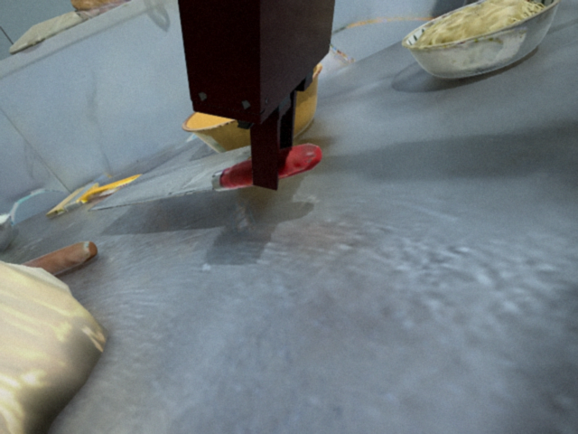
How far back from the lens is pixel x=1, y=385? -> Approximately 23.4 cm.
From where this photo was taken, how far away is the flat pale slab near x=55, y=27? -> Depth: 59.8 cm.
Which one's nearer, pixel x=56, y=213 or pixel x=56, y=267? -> Pixel x=56, y=267, it seems.
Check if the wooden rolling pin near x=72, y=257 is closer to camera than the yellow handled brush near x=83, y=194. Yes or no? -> yes
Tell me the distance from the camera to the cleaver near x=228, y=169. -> Maybe 33.4 cm.
